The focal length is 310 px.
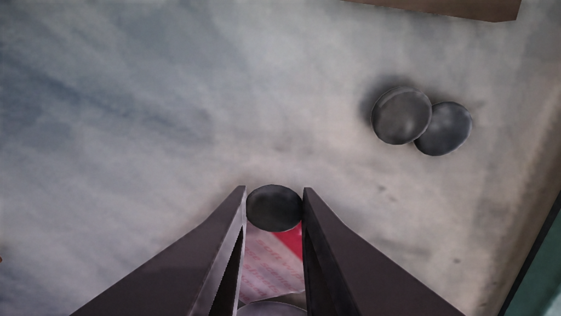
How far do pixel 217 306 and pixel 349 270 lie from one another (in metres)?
0.050

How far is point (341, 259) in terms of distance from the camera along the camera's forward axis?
0.065 meters

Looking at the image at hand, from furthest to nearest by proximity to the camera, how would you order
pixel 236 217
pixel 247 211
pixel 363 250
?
pixel 247 211 → pixel 236 217 → pixel 363 250

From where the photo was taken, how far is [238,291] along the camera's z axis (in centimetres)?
10.3

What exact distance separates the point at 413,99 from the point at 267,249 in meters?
0.091

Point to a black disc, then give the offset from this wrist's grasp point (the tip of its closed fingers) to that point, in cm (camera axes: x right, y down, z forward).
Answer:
(269, 214), offset (-0.2, 0.5, -0.2)

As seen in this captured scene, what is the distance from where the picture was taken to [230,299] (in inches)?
3.71

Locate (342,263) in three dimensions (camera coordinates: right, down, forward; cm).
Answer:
(1.3, 2.1, 6.4)

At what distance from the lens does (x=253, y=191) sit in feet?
0.369

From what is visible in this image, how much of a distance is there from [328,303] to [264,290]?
3.53 inches

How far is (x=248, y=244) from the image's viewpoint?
147mm

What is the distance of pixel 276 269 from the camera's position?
15.8 cm

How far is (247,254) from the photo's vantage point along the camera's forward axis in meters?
0.155

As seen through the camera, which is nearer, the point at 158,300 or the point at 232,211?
the point at 158,300

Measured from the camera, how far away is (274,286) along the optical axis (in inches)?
6.74

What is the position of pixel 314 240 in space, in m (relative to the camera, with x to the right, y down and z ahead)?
(0.009, 0.023, 0.088)

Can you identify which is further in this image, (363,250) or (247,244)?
(247,244)
